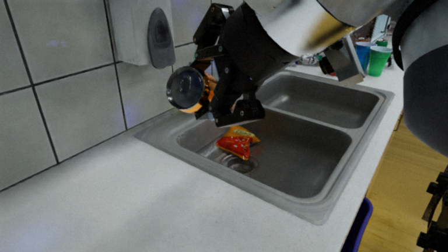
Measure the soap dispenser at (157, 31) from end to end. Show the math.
Physical size ~ 13.8 cm
Edges: (154, 9), (164, 68)
Apparent size = sqrt((164 - 154)**2 + (68 - 9)**2) = 60 px
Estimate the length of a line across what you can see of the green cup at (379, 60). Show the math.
Physical size ~ 13.8 cm
Edges: (378, 76), (381, 46)
Apparent size = sqrt((381 - 378)**2 + (76 - 46)**2) = 30 px
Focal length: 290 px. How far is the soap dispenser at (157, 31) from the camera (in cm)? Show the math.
Depth = focal length * physical size / apparent size = 290 * 13.8 / 60 = 66.7 cm
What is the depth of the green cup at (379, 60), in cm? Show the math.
Depth = focal length * physical size / apparent size = 290 * 13.8 / 30 = 133.4 cm
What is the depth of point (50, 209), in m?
0.573
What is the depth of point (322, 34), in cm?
21.4
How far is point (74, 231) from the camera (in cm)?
52.7
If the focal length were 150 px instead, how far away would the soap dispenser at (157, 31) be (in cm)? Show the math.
Depth = focal length * physical size / apparent size = 150 * 13.8 / 60 = 34.5 cm
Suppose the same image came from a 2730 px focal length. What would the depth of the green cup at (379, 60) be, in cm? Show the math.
Depth = focal length * physical size / apparent size = 2730 * 13.8 / 30 = 1255.8 cm
